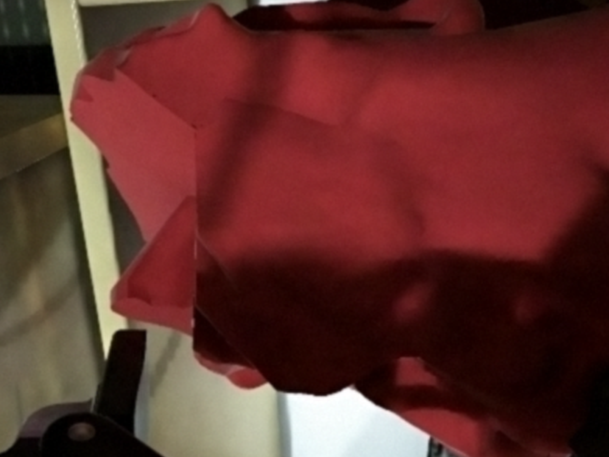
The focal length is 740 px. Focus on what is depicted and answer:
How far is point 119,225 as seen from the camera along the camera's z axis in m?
0.25

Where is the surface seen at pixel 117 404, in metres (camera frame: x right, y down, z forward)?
(-0.030, 0.029, 0.118)

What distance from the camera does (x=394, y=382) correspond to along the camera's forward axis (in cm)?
16.4

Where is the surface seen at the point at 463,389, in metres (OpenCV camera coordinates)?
(0.032, 0.033, 0.159)

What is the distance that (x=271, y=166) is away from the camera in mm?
152

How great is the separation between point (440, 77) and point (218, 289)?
6.3 cm

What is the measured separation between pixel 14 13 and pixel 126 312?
651 mm

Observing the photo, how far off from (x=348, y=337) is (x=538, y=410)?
0.130 ft

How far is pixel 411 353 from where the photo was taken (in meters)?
0.15

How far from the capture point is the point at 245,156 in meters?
0.15

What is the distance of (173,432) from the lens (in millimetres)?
305

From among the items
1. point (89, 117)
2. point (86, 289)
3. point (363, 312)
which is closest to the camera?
point (363, 312)

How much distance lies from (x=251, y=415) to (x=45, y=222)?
5.92 inches

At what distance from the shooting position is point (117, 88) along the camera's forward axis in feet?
0.53

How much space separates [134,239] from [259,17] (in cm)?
10.9

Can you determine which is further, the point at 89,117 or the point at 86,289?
the point at 86,289

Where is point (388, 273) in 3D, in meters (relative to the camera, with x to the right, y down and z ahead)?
(0.016, 0.009, 0.151)

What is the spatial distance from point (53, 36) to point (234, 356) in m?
0.12

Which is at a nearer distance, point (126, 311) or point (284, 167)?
point (284, 167)

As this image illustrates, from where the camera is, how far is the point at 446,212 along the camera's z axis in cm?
15.6

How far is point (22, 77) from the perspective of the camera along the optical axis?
2.535ft

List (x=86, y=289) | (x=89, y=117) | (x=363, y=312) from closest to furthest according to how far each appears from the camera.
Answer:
(x=363, y=312)
(x=89, y=117)
(x=86, y=289)

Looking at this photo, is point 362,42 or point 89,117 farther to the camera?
point 89,117
